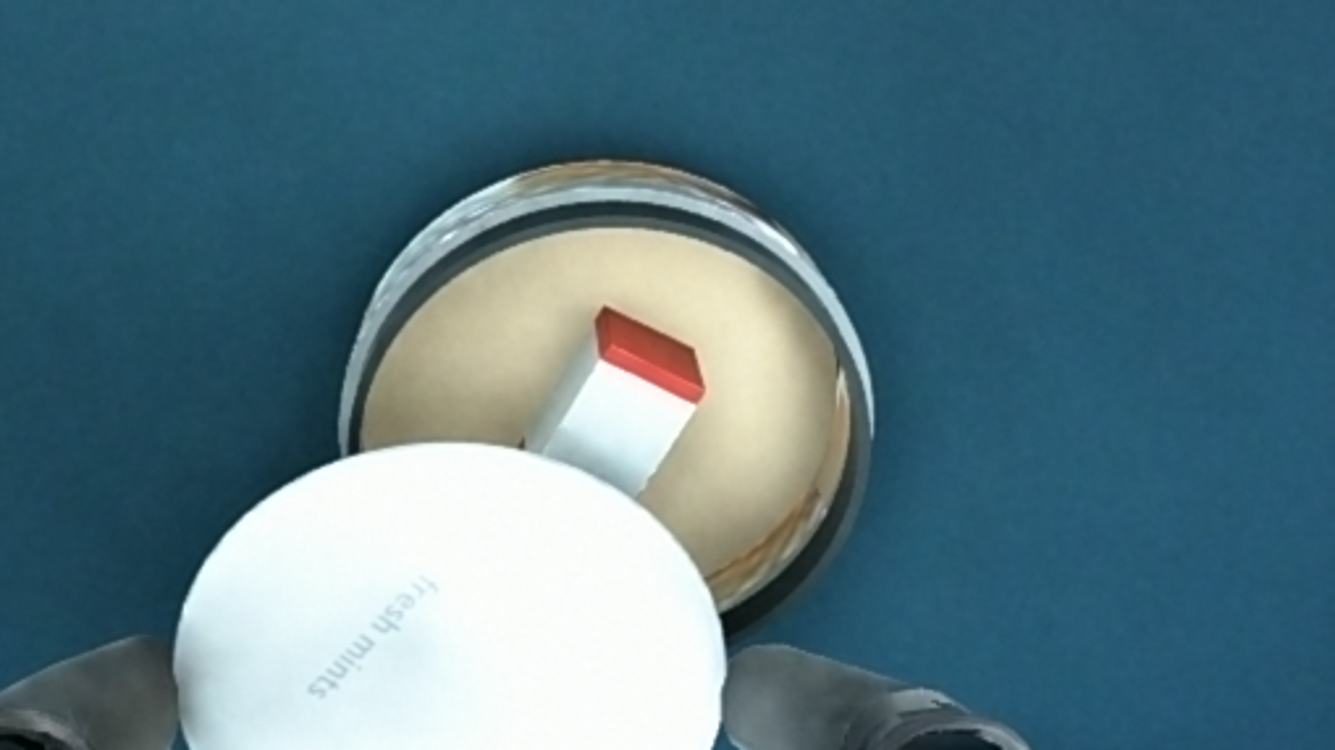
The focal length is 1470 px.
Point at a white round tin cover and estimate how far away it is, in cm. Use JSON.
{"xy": [310, 656], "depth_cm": 19.5}
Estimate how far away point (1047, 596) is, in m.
0.240
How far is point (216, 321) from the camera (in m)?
0.224
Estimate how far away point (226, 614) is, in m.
0.193
